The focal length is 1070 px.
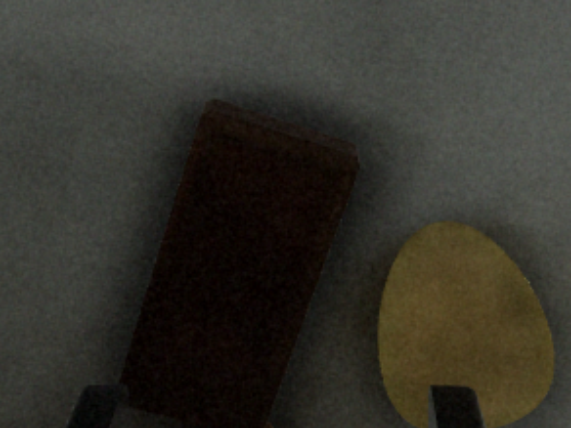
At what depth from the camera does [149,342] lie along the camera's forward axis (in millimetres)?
222

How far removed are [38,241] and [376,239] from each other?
7.1 cm

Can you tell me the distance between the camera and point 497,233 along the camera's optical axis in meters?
0.223

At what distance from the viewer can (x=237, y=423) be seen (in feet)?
0.751

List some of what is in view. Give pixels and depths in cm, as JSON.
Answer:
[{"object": "yellow food slice", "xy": [476, 339], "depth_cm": 22.1}, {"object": "brown bar", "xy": [276, 237], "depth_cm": 21.3}]

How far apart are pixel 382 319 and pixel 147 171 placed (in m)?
0.057

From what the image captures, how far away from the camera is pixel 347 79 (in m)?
0.211

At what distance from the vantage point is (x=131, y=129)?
0.707 ft

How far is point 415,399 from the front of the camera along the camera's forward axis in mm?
227

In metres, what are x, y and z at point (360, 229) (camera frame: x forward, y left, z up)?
(0.223, -0.016, -0.003)

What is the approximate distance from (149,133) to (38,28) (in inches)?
1.18

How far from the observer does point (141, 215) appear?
0.730ft

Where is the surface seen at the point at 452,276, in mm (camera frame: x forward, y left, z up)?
(220, -34, -13)

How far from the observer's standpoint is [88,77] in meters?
0.211

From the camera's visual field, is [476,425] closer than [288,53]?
Yes

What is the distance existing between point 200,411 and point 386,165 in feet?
0.214
